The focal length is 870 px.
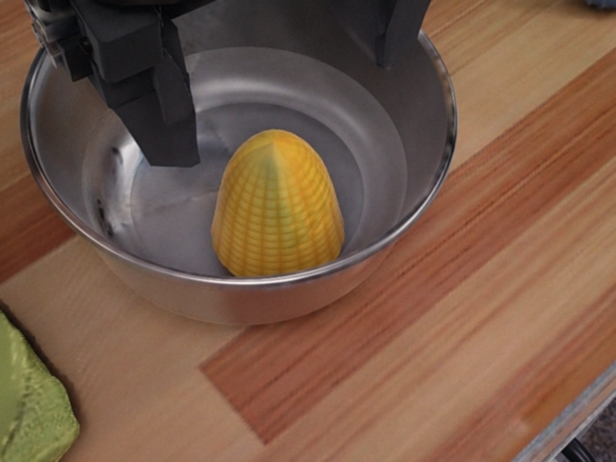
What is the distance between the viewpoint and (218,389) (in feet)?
0.792

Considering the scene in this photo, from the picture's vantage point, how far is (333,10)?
219 mm

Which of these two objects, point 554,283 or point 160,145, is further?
point 554,283

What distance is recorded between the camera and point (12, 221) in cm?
27.0

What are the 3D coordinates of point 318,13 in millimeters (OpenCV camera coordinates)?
(3, -68, 273)

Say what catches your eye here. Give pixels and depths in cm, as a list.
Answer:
- yellow corn (265, 220): 23.7 cm

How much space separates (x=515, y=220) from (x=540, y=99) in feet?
0.170

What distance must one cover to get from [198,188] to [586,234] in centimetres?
12.2

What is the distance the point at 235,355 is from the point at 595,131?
14.2 centimetres

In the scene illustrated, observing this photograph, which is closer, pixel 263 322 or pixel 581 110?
pixel 263 322

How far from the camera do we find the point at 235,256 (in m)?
0.252

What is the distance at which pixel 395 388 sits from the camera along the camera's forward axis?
0.794ft

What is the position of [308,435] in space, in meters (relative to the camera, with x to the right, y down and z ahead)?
(0.000, 0.055, 0.234)

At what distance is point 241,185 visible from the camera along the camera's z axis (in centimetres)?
23.6

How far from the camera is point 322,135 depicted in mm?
286

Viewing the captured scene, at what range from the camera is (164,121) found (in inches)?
7.10

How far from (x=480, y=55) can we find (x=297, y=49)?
0.069m

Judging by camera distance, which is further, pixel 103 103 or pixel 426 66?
pixel 103 103
